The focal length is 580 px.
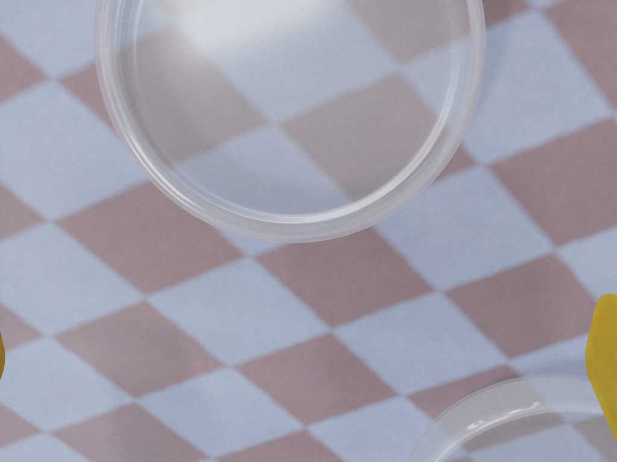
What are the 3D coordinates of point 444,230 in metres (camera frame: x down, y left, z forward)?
(0.000, -0.036, 0.155)

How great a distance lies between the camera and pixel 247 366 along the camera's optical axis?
6.88 inches

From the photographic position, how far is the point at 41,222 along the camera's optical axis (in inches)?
6.12

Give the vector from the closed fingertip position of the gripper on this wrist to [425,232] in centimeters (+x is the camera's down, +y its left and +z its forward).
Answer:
(-1.5, -3.4, 6.3)

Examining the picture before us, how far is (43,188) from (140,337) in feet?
0.166

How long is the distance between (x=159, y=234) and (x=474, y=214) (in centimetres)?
8.4

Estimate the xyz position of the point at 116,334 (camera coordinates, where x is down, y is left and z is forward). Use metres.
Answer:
(0.030, 0.056, 0.170)

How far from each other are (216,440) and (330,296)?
2.55 inches

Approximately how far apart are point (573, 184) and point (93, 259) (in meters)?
0.129

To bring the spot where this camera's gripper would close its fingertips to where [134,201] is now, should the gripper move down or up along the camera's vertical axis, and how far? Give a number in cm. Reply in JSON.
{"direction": "up", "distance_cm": 2.3}

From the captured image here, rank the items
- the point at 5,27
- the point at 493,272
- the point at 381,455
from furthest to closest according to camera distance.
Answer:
the point at 381,455, the point at 493,272, the point at 5,27

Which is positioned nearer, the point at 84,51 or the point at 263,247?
the point at 84,51

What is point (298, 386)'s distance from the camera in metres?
0.178

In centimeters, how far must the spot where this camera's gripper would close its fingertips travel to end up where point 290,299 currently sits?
7.2

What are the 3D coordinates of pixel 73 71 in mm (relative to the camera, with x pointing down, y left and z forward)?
(-38, 56, 139)

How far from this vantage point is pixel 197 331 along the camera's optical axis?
6.68 inches

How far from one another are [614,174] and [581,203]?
1.0 cm

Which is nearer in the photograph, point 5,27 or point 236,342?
point 5,27

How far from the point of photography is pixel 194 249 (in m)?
0.158

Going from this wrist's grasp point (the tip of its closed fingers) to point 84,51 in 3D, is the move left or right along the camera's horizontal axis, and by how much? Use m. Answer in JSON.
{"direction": "left", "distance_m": 0.050}

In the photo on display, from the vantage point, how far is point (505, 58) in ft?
0.448

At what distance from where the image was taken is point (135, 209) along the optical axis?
0.154 meters

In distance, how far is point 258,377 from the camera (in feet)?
0.579

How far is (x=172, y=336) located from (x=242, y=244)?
3.7 cm

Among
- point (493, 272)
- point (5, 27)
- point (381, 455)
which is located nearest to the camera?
point (5, 27)

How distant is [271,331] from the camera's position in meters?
0.169

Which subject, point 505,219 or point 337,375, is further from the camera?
point 337,375
